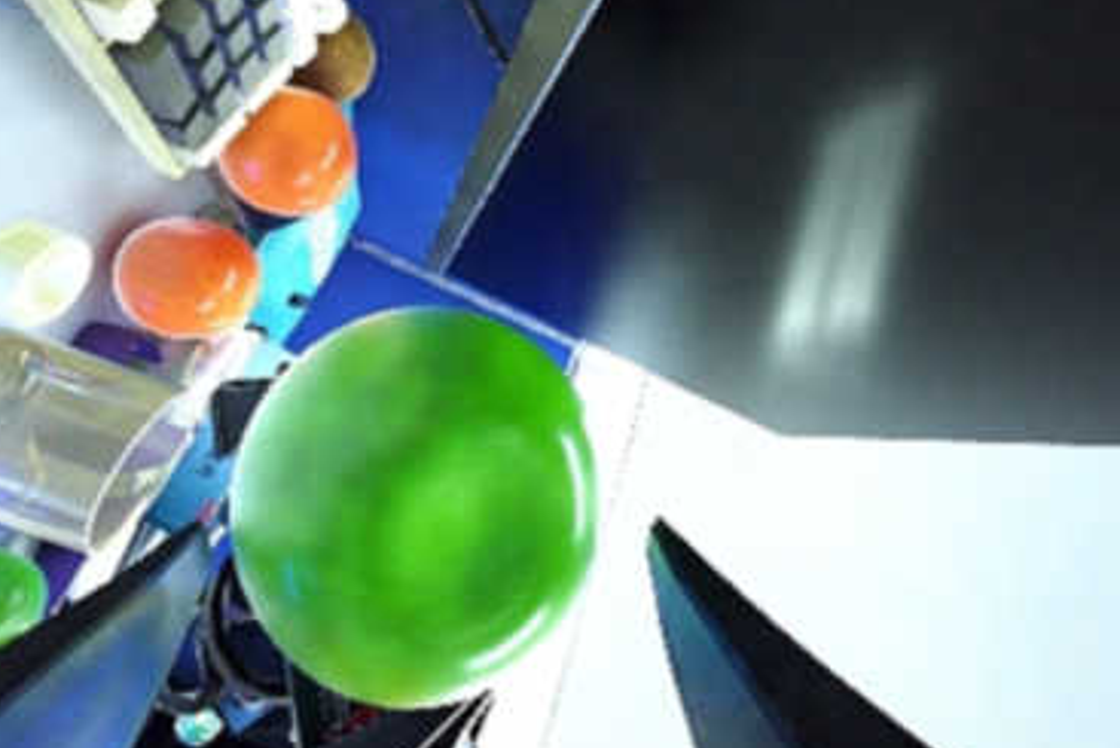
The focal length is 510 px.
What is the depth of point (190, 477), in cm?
35.9
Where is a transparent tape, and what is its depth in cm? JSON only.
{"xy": [7, 282], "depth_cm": 21.3}
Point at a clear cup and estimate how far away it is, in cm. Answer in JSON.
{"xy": [47, 447], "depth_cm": 20.4}
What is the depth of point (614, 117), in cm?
18.5
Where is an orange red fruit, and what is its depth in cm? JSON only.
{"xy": [276, 151], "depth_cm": 26.8}
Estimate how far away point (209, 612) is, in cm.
16.8
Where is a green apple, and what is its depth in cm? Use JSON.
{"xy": [373, 468], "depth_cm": 7.8}
